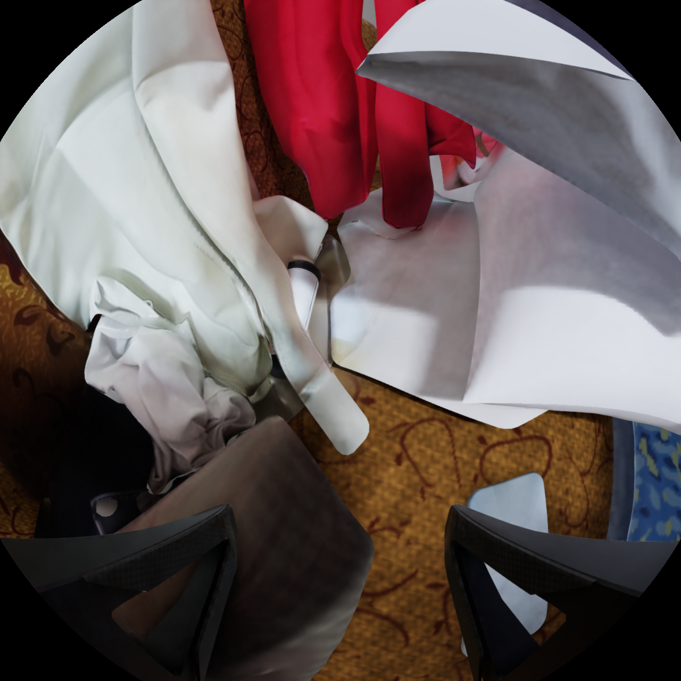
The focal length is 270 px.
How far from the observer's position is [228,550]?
60 mm

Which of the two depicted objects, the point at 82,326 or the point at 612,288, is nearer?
the point at 612,288

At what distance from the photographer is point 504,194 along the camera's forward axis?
20.7 centimetres

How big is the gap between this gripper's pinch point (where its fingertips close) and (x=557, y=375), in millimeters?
138

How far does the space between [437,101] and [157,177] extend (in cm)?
18.9

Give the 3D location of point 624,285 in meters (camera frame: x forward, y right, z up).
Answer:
(0.102, 0.180, 0.035)

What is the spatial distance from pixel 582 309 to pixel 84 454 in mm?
391

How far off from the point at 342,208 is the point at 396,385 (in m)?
0.223

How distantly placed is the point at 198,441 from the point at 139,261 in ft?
0.491

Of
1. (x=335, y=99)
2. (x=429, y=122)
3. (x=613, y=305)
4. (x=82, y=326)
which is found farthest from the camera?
(x=429, y=122)

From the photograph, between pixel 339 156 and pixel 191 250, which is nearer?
pixel 191 250

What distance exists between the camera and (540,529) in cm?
13.6

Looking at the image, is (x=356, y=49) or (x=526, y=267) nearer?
(x=526, y=267)

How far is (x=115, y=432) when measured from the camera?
0.165m

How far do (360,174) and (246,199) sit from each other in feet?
0.542

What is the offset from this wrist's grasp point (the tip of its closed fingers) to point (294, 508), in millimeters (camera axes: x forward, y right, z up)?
(32, -20, -14)

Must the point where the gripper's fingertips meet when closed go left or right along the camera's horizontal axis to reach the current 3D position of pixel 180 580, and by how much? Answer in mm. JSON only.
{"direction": "left", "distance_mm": 51}

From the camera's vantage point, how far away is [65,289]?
13.5 cm

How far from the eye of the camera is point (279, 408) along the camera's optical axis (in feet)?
0.759

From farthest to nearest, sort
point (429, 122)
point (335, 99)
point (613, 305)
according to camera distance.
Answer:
point (429, 122) → point (335, 99) → point (613, 305)

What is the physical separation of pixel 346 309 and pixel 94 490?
0.298m

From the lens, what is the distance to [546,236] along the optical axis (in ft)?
0.457

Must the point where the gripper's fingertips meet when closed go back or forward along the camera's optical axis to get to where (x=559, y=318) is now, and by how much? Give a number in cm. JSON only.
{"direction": "forward", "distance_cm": 4.7}

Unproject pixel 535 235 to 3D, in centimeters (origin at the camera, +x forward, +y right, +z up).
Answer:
(14.7, 13.7, 7.4)

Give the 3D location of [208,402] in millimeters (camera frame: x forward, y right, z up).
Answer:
(186, -100, -47)

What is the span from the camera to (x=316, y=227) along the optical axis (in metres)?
0.315

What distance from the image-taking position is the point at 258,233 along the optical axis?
6.98 inches
